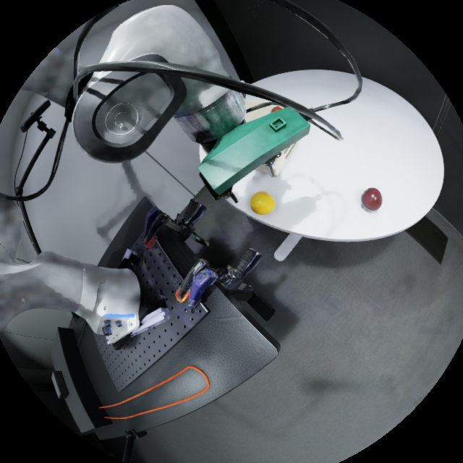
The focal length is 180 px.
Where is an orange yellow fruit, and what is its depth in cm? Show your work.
Position in the image: (265, 204)
Opposite edges: (249, 202), (275, 202)
Apparent span = 275 − 249 = 26 px
Physical span ≈ 6.1 cm
Depth = focal length × physical span ÷ apparent span = 180 × 6.1 ÷ 26 = 42.2 cm
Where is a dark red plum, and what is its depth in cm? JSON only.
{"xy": [368, 201], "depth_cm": 29.8}
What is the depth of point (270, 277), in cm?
109.1
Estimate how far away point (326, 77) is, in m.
0.55
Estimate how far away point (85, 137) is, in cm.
9.6
